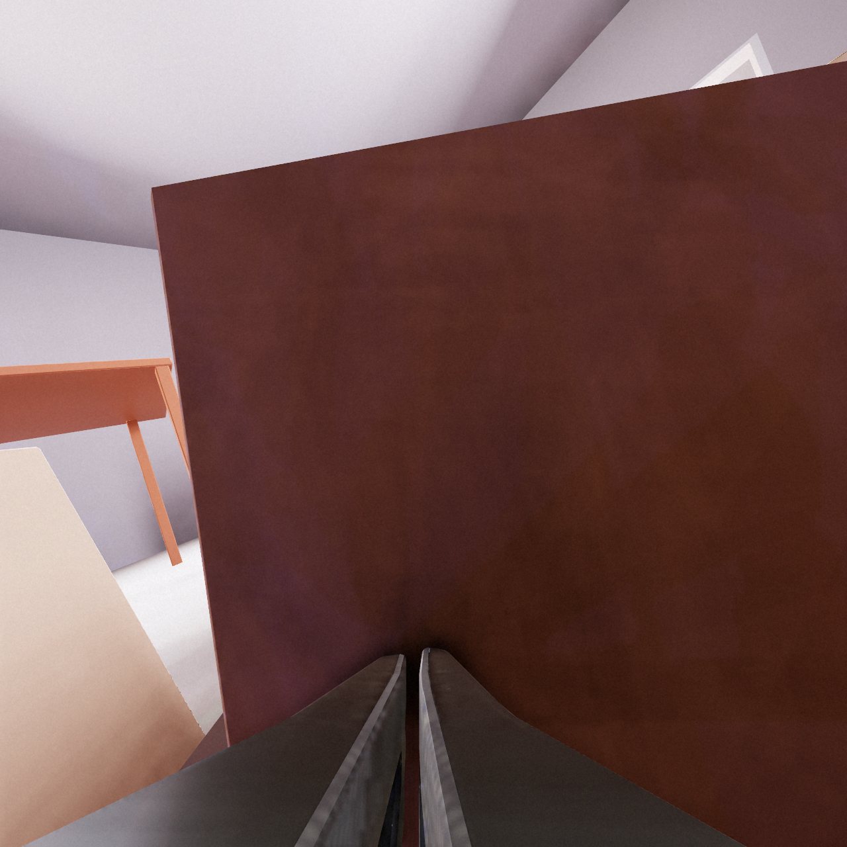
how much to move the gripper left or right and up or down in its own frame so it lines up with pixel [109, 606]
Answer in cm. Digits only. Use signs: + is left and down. (23.8, 7.0)
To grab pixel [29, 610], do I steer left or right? left
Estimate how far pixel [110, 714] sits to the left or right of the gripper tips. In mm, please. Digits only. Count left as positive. 208
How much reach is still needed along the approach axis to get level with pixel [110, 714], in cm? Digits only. 16.5
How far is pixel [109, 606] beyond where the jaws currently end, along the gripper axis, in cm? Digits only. 18.7
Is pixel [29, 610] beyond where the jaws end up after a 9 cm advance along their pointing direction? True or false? true
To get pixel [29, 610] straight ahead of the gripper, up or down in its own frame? down
